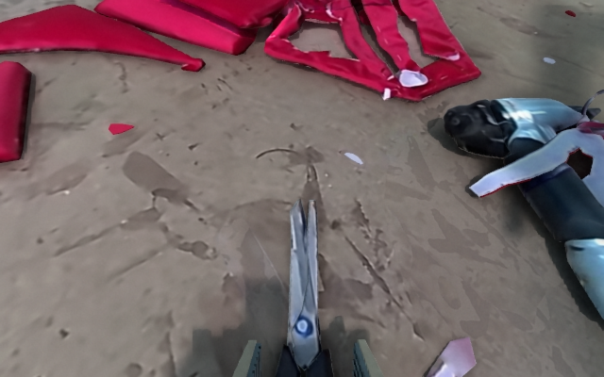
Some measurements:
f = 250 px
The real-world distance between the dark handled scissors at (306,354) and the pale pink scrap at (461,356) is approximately 10 cm.
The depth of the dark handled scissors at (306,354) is 16 cm.
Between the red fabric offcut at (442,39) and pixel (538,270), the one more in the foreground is pixel (538,270).
